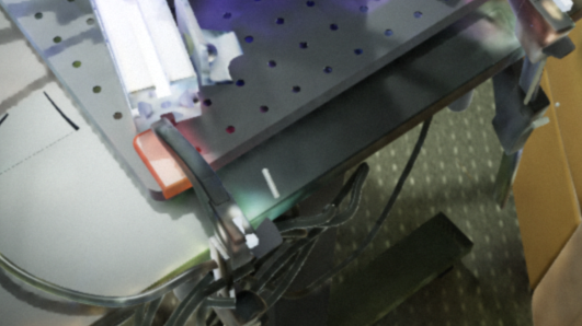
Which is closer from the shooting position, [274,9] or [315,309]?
[274,9]

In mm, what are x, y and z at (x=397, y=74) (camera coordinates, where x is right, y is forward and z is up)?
(69, 576, 58)

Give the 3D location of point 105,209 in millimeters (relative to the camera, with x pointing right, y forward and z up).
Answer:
(-113, 520, -28)

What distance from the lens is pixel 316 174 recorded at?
535 mm

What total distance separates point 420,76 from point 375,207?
0.80m

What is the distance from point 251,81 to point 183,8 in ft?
0.20

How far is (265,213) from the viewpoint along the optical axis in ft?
1.71

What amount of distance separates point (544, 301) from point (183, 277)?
0.75 meters

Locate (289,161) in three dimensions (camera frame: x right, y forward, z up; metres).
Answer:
(-0.001, 0.540, 0.001)

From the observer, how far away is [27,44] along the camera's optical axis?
1.923 ft

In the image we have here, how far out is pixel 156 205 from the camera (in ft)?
1.71

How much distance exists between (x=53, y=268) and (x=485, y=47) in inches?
12.40

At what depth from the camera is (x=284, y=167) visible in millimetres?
537

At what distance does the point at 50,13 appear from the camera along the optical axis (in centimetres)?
58.4

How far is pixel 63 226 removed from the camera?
0.51 metres

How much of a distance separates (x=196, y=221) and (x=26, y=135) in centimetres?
12.7

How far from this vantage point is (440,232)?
125.4cm

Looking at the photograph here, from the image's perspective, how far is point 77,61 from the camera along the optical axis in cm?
56.4

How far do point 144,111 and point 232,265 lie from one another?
0.370 feet
